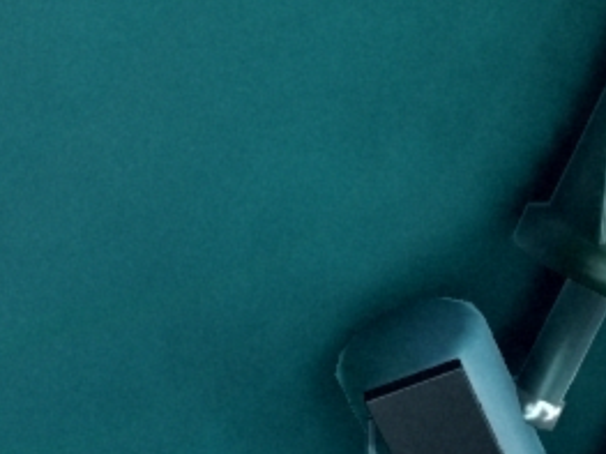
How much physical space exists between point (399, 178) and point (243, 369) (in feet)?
0.138

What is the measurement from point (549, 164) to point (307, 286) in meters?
0.045

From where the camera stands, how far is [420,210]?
0.680ft

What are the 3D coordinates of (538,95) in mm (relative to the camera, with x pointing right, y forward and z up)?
(38, 205, 21)

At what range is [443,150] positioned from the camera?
204mm

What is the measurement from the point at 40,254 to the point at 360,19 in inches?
2.45

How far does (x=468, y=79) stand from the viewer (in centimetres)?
20.0

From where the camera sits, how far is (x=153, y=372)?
8.10 inches

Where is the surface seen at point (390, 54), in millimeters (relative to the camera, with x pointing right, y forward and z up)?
(14, 196, 27)

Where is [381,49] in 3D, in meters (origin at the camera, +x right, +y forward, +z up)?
(0.012, 0.195, 0.028)

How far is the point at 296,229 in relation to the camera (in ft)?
0.665

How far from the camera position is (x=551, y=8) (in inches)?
7.86

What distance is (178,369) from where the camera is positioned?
0.679 ft

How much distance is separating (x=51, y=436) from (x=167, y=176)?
5.0cm

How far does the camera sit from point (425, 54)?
0.197m

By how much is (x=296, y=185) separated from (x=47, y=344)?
0.158 feet

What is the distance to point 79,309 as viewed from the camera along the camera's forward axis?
19.8cm
